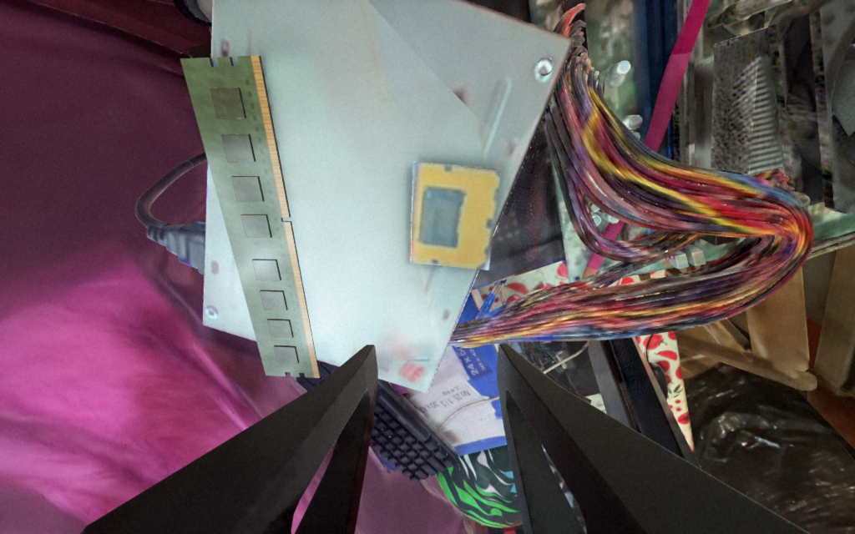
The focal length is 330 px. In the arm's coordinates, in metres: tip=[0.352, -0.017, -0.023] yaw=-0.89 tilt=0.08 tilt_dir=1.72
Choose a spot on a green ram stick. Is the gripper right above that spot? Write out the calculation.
Green ram stick: pixel (239, 108)
Spot straight below the gripper: (440, 315)
Error right in the image ≈ -0.067 m
Error up in the image ≈ 0.081 m
Image right, in the arm's axes = (cos(yaw), sin(yaw)) = (cos(-0.89), sin(-0.89)) = (0.629, -0.777)
Image up, in the arm's axes = (-sin(yaw), cos(yaw)) = (0.777, 0.629)
Move = error right * image right + error up * image up = -0.067 * (0.629, -0.777) + 0.081 * (0.777, 0.629) = (0.021, 0.103) m
Target = tip + move = (0.352, -0.017) + (0.021, 0.103) = (0.373, 0.086) m
Distance to move = sqrt(0.021^2 + 0.103^2) = 0.105 m
Lined up (within 0.02 m)? 0.105 >= 0.02, so no
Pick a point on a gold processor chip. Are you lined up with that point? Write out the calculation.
Gold processor chip: pixel (464, 212)
Spot straight below the gripper: (440, 315)
Error right in the image ≈ 0.009 m
Error up in the image ≈ 0.045 m
Image right, in the arm's axes = (cos(yaw), sin(yaw)) = (cos(-0.89), sin(-0.89)) = (0.629, -0.777)
Image up, in the arm's axes = (-sin(yaw), cos(yaw)) = (0.777, 0.629)
Move = error right * image right + error up * image up = 0.009 * (0.629, -0.777) + 0.045 * (0.777, 0.629) = (0.041, 0.021) m
Target = tip + move = (0.352, -0.017) + (0.041, 0.021) = (0.393, 0.004) m
Distance to move = sqrt(0.041^2 + 0.021^2) = 0.046 m
Lined up (within 0.02 m)? 0.046 >= 0.02, so no
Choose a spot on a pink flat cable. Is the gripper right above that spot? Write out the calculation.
Pink flat cable: pixel (665, 112)
Spot straight below the gripper: (440, 315)
Error right in the image ≈ 0.098 m
Error up in the image ≈ 0.076 m
Image right, in the arm's axes = (cos(yaw), sin(yaw)) = (cos(-0.89), sin(-0.89)) = (0.629, -0.777)
Image up, in the arm's axes = (-sin(yaw), cos(yaw)) = (0.777, 0.629)
Move = error right * image right + error up * image up = 0.098 * (0.629, -0.777) + 0.076 * (0.777, 0.629) = (0.121, -0.028) m
Target = tip + move = (0.352, -0.017) + (0.121, -0.028) = (0.473, -0.045) m
Distance to move = sqrt(0.121^2 + (-0.028)^2) = 0.124 m
Lined up (within 0.02 m)? 0.124 >= 0.02, so no
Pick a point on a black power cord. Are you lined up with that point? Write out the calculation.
Black power cord: pixel (176, 173)
Spot straight below the gripper: (440, 315)
Error right in the image ≈ -0.184 m
Error up in the image ≈ 0.049 m
Image right, in the arm's axes = (cos(yaw), sin(yaw)) = (cos(-0.89), sin(-0.89)) = (0.629, -0.777)
Image up, in the arm's axes = (-sin(yaw), cos(yaw)) = (0.777, 0.629)
Move = error right * image right + error up * image up = -0.184 * (0.629, -0.777) + 0.049 * (0.777, 0.629) = (-0.078, 0.174) m
Target = tip + move = (0.352, -0.017) + (-0.078, 0.174) = (0.274, 0.157) m
Distance to move = sqrt((-0.078)^2 + 0.174^2) = 0.191 m
Lined up (within 0.02 m)? 0.191 >= 0.02, so no
